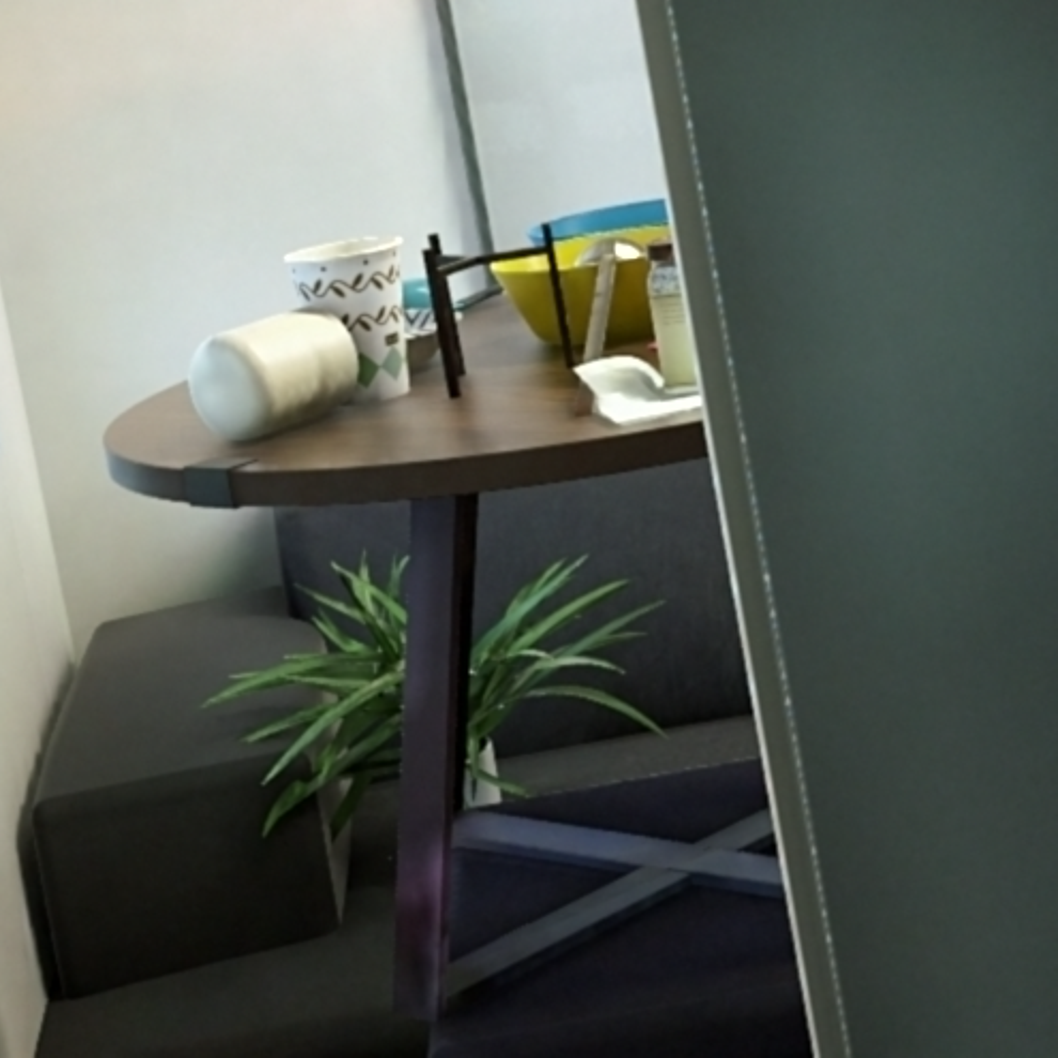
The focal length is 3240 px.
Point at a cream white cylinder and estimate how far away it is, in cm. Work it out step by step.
Pixel: (317, 372)
Endpoints: (192, 400), (354, 346)
Span in the image = sqrt((354 - 192)^2 + (400 - 346)^2) = 171 px
Actual span: about 12.3 cm
Depth = focal length * actual span / span in the image = 3240 * 12.3 / 171 = 233.1 cm
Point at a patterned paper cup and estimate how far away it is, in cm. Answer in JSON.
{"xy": [353, 278], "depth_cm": 235.7}
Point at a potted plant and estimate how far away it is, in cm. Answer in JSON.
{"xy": [392, 635], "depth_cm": 333.7}
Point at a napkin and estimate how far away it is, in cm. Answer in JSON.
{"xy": [623, 377], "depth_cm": 220.2}
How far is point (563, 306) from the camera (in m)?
2.38
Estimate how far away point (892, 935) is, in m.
0.92
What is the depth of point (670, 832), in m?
2.63
